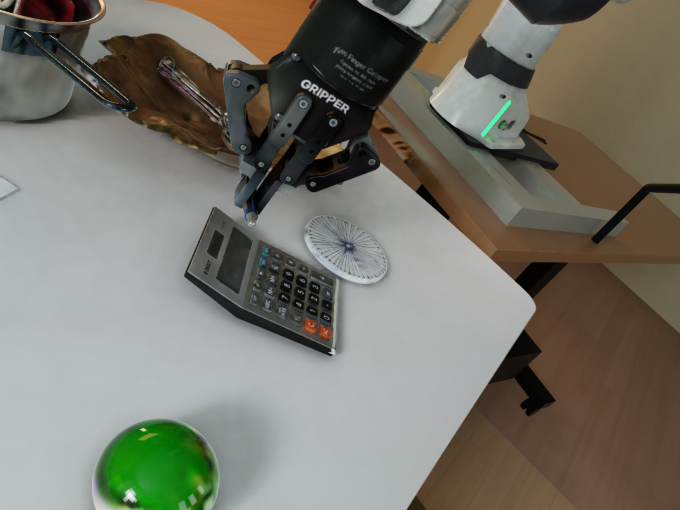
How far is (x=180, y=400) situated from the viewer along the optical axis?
37.3 centimetres

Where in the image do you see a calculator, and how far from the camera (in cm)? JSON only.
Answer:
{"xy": [216, 262], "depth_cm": 45.4}

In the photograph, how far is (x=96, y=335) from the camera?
377 millimetres

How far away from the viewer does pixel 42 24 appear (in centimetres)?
44.4

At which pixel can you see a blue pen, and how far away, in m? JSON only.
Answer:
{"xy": [248, 206], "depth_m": 0.419}

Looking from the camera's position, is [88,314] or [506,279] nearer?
[88,314]

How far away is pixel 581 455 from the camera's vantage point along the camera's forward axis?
1.829 metres

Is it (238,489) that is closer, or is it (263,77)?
(238,489)

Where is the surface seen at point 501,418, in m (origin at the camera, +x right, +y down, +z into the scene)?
(0.520, 0.527, 1.762)

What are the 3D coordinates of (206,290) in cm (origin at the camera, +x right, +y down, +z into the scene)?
(-10.5, 2.8, 43.3)

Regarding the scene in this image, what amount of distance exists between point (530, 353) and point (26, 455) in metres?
1.571

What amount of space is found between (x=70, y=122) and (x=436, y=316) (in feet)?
1.407

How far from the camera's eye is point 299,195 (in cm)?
65.5

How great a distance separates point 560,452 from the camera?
1.783 metres

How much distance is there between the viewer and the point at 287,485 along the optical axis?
1.199 ft

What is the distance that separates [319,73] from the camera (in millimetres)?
343

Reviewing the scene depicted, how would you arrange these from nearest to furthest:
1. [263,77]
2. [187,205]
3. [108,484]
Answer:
[108,484] → [263,77] → [187,205]

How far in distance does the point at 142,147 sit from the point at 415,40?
34.1 cm

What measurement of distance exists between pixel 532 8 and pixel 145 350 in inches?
14.59

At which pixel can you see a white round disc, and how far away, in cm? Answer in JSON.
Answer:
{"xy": [366, 259], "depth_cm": 60.6}

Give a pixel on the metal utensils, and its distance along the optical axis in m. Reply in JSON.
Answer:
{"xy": [180, 76], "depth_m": 0.651}
